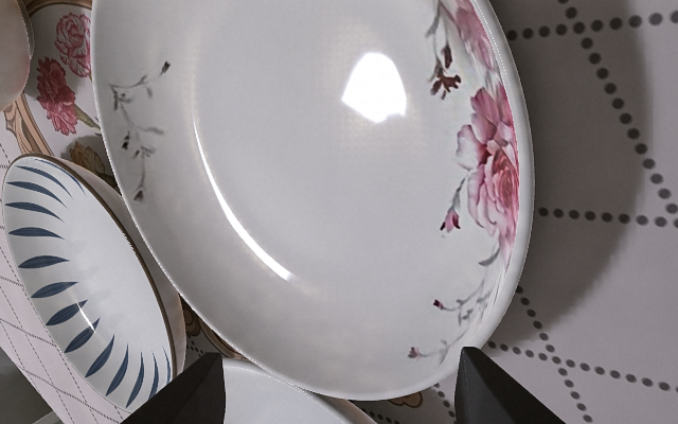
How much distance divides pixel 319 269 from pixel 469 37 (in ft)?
0.413

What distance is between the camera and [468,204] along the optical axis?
0.630 feet

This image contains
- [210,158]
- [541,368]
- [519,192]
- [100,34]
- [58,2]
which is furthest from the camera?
[58,2]

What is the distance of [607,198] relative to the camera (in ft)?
0.572

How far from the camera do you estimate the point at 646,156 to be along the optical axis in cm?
16.3

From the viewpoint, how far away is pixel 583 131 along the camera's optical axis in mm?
172

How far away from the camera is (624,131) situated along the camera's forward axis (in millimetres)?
165

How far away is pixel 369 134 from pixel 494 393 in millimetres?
138

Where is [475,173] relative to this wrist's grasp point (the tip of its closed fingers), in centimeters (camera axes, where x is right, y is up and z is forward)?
(4.5, 4.4, 7.5)

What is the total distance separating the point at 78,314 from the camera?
426 mm

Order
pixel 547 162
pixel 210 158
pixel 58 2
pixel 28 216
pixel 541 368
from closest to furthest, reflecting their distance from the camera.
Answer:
pixel 547 162 → pixel 541 368 → pixel 210 158 → pixel 58 2 → pixel 28 216

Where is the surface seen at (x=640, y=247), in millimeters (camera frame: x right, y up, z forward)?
(92, -11, 173)

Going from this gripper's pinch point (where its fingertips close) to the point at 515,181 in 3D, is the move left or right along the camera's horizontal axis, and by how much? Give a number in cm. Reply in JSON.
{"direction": "right", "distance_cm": 5.1}

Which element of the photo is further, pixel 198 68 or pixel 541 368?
pixel 198 68

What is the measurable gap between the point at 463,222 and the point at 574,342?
2.30 inches

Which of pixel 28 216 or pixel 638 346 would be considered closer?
pixel 638 346

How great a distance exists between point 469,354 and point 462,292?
0.328ft

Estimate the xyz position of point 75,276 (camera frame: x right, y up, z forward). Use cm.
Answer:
(-19.4, -4.7, 41.7)

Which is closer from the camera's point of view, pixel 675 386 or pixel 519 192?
pixel 519 192

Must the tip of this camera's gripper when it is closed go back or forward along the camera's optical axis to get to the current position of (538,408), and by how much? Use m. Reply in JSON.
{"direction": "back", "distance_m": 0.031}

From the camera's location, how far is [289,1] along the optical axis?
21.0cm

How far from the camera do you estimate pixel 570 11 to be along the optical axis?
0.162 meters

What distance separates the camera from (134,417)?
0.263ft

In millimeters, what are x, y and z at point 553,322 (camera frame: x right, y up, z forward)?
(76, -39, 201)

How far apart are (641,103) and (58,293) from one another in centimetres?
40.9

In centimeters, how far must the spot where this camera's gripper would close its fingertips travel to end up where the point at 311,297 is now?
14.9

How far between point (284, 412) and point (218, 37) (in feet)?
0.656
